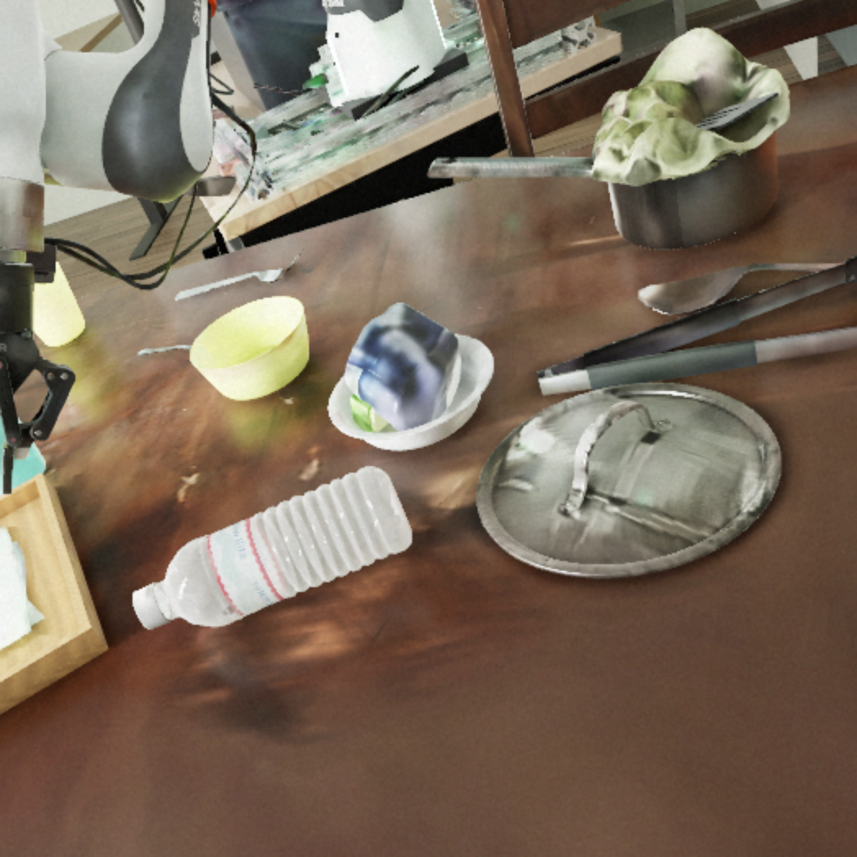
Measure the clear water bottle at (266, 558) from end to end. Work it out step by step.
True size ~ 18.0 cm
Edge pixels: (159, 603), (400, 502)
Size in the image = sqrt((400 - 159)**2 + (603 - 502)**2) = 261 px
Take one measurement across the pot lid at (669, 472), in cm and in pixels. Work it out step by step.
True size ~ 19.1 cm
Edge pixels: (477, 505), (781, 454)
Size in the image = sqrt((781 - 477)**2 + (505 - 454)**2) = 308 px
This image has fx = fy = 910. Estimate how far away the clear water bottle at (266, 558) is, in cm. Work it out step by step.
Distance from the camera = focal length * true size / size in the image = 910 * 18.0 / 261 = 62.8 cm
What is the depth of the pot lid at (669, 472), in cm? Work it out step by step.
Distance from the camera = focal length * true size / size in the image = 910 * 19.1 / 308 = 56.4 cm
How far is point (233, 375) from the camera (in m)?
0.83
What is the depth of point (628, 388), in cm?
66.4
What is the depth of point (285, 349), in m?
0.83
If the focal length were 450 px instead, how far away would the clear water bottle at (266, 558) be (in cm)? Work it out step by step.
Distance from the camera = focal length * true size / size in the image = 450 * 18.0 / 261 = 31.0 cm
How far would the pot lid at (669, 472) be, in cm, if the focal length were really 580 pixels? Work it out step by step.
Distance from the camera = focal length * true size / size in the image = 580 * 19.1 / 308 = 36.0 cm
